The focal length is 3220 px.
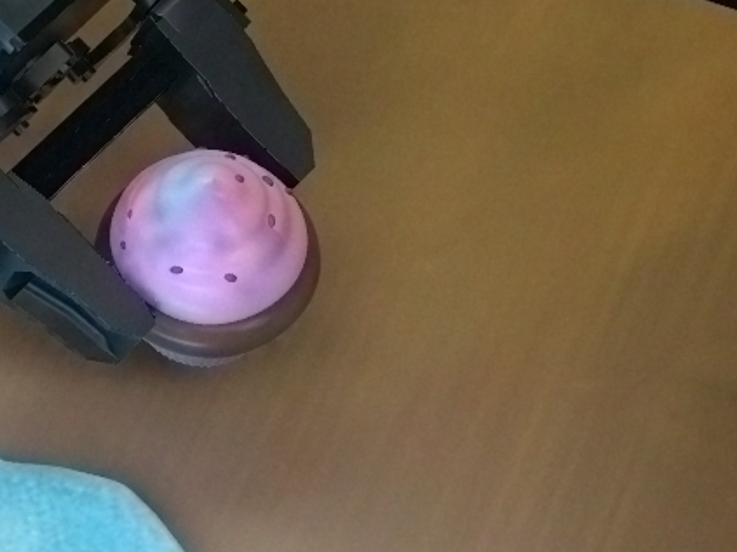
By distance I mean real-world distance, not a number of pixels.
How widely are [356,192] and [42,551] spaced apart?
0.408 ft

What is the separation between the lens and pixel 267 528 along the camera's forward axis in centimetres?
72.7

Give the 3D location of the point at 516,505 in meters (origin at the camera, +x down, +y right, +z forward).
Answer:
(0.052, 0.034, 0.733)

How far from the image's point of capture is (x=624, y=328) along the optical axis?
29.99 inches

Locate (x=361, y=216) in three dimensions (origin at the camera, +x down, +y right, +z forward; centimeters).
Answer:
(-1.4, -0.2, 77.6)

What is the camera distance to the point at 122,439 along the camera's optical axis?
738 mm

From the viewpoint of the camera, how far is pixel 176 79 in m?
0.723

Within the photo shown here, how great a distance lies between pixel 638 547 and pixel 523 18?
153 millimetres

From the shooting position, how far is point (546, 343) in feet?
2.487

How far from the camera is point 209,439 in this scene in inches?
29.09

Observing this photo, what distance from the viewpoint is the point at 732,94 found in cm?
80.2

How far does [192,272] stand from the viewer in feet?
2.275

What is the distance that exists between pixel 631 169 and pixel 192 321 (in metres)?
0.140

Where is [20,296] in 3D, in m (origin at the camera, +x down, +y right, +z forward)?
(0.005, -0.077, 0.708)

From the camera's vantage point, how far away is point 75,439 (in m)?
0.737
